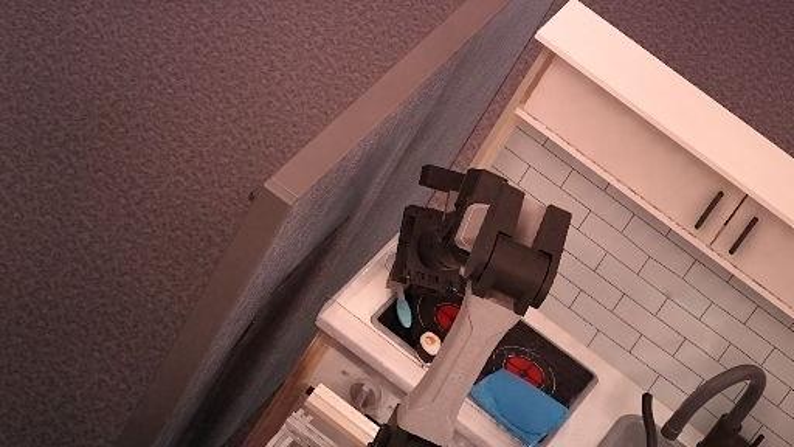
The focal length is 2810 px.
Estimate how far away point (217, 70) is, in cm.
490.4
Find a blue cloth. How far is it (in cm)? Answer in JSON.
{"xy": [501, 402], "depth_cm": 360.5}
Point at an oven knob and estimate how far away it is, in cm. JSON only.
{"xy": [363, 395], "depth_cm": 359.8}
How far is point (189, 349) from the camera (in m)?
3.52
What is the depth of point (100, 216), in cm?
451.5
